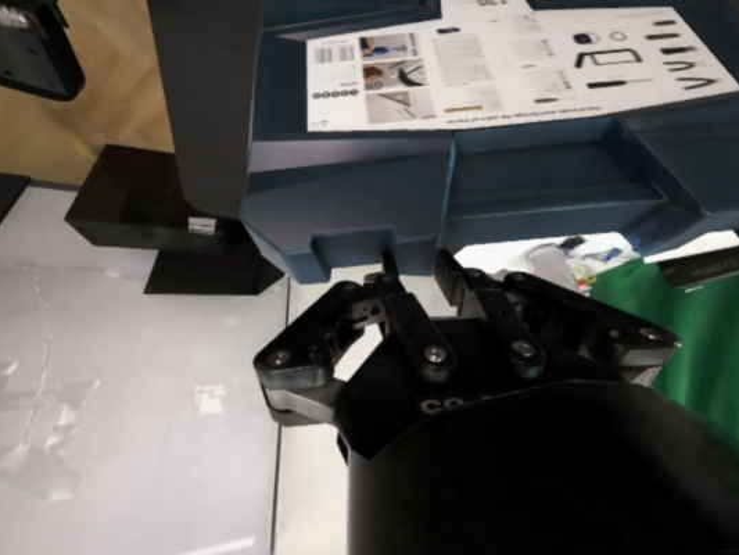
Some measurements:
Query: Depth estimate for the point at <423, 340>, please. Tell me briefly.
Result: 7.8 centimetres, roughly.
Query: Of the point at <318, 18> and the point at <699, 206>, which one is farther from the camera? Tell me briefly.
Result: Probably the point at <318, 18>.
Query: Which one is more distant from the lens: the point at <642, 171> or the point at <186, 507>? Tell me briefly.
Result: Looks like the point at <186, 507>.
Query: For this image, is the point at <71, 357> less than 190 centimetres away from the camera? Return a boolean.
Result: true
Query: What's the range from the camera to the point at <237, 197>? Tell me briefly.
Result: Depth: 52.7 centimetres.
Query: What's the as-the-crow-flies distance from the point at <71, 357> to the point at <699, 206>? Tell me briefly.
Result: Around 162.8 centimetres, point to point.
